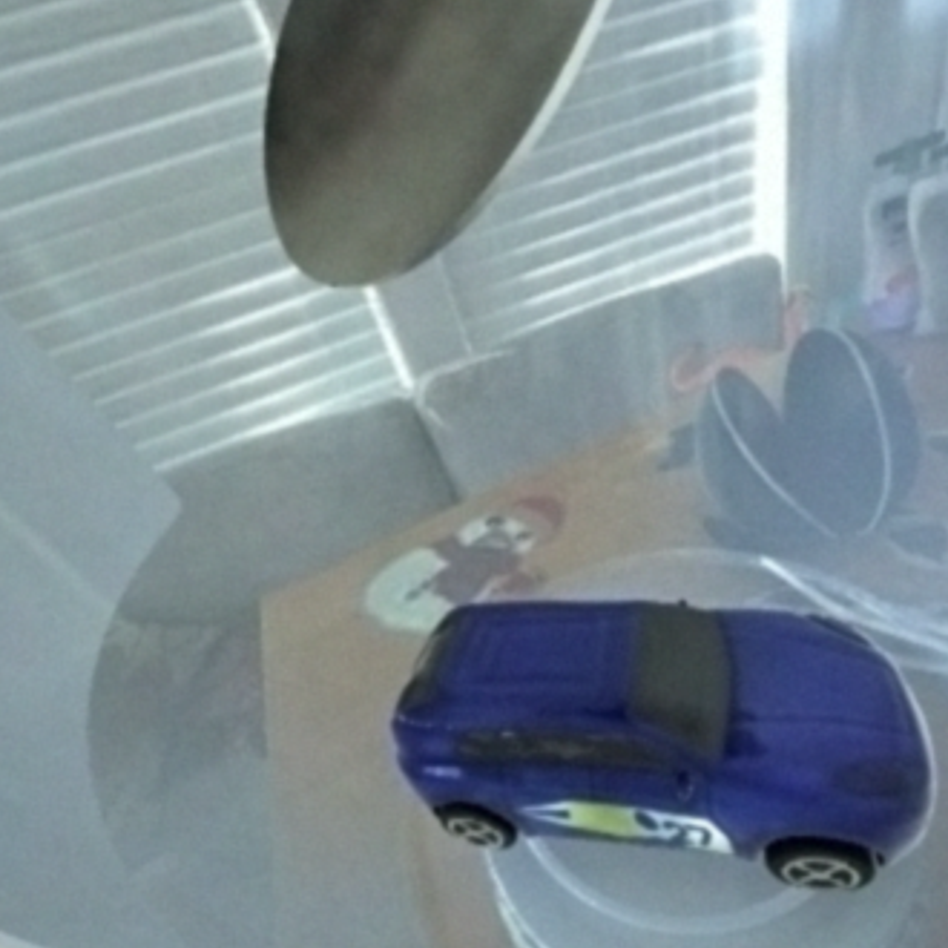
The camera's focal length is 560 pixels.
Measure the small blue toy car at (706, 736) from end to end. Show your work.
Physical size ≈ 6.4 cm
Edges: (399, 697), (933, 765)
Size in the image = √((933 - 399)² + (765 - 697)²) = 538 px
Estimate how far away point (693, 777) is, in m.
0.06
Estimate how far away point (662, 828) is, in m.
0.07
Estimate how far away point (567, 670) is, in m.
0.07
